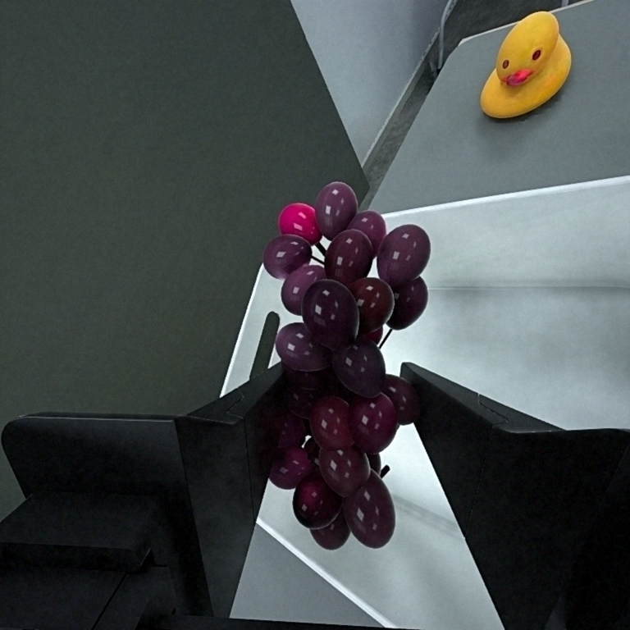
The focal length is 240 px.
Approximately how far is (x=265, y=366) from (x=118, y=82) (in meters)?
1.106

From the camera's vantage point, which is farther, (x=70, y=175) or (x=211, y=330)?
(x=211, y=330)

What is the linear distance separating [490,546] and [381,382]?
0.044m

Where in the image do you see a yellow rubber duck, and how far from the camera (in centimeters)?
[537,39], 18.3 centimeters

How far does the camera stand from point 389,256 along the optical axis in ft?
0.264

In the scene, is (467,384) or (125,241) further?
(125,241)

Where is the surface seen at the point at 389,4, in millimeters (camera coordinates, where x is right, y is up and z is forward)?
(344, 1438, 1097)

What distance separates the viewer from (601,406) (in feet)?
0.480

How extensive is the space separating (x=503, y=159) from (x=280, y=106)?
886 millimetres

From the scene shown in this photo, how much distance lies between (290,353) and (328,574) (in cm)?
11.9

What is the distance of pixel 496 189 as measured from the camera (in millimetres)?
224

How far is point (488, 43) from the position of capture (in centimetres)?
28.5

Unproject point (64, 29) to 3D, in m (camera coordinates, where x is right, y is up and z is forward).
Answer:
(-0.502, 0.571, 0.475)

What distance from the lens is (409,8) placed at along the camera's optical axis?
1.191 metres

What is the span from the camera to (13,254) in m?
0.534

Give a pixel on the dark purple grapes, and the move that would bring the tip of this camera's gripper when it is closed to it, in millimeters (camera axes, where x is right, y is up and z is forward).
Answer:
(347, 441), offset (-1, -18, -26)

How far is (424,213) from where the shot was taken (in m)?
0.155

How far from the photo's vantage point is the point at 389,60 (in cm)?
122.0

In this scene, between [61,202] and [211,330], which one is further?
[211,330]
